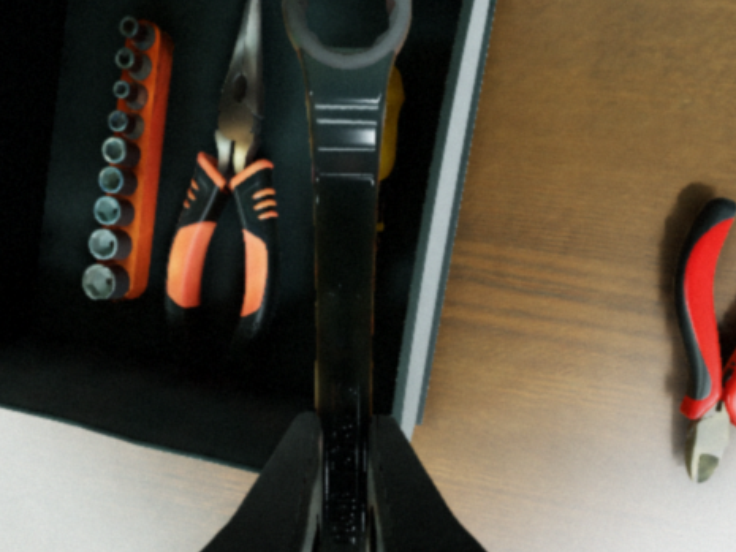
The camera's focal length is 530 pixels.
The depth of the surface at [459, 241] is 22.8 cm.
From where the picture was taken, the steel socket at pixel [102, 285] is about 23.6 cm away.
In this image, the depth of the red handled cutting pliers at pixel [716, 394] is roughly 20.1 cm.
Of the surface at [72, 437] and the surface at [247, 141], the one nearer the lens is the surface at [247, 141].
